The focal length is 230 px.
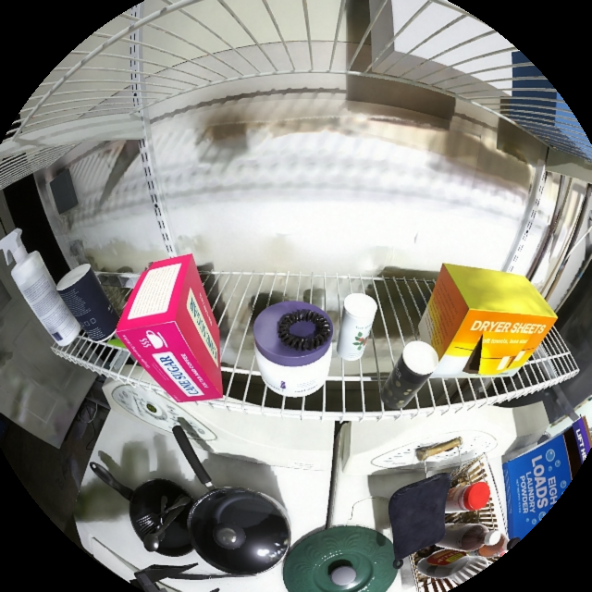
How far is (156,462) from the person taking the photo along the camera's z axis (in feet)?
1.331

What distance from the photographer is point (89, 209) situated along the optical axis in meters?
0.420

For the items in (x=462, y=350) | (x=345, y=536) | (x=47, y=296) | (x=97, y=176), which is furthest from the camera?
(x=97, y=176)

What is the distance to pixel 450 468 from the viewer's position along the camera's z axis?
0.364 m

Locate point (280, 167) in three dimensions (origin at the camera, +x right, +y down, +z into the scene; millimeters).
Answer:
(-27, -228, 364)

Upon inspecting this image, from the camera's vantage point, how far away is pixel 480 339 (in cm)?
21.0

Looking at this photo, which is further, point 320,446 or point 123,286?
point 123,286

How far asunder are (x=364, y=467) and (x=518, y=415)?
1.589 feet

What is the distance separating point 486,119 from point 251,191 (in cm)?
49.3

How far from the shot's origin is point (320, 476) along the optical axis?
0.410 metres

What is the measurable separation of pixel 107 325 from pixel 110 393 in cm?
32.2

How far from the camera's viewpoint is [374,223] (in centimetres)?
41.8

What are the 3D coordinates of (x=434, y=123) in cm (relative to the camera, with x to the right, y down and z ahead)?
(24.2, -30.2, 26.8)

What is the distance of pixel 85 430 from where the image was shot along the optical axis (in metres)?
1.069

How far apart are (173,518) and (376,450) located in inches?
19.29

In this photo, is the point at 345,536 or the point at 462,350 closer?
the point at 462,350

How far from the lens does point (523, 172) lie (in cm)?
26.7
